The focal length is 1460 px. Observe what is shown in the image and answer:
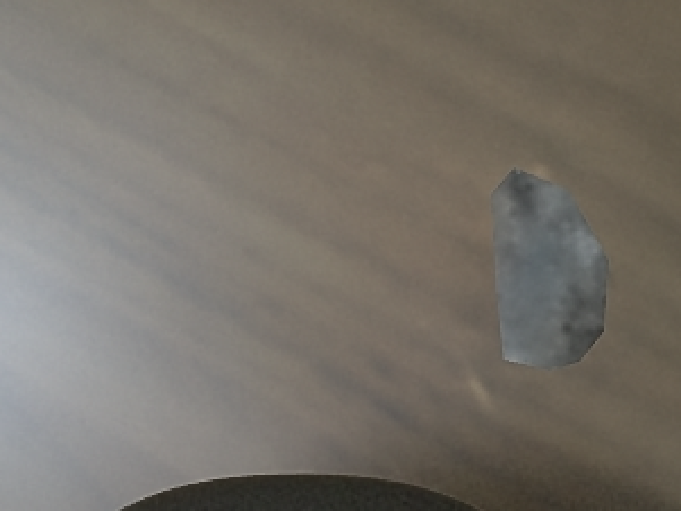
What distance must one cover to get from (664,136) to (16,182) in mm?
89

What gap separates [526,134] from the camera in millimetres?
202

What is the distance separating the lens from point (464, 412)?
0.20 meters

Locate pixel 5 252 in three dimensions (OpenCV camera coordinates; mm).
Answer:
(-47, -1, 203)

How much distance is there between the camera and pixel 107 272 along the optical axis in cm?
20.3

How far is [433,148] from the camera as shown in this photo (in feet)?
0.66

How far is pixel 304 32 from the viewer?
0.666 feet

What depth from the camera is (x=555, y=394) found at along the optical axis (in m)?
0.20

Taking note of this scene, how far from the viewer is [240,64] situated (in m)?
0.20

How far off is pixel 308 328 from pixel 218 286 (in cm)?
1.4

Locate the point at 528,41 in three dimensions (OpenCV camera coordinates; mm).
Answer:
(25, -29, 202)

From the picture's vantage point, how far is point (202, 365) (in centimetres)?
20.2

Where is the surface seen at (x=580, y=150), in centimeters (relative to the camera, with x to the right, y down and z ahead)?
(3.2, -1.4, 20.2)

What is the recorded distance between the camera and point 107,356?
0.665 feet

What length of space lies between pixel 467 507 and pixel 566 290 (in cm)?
6.1
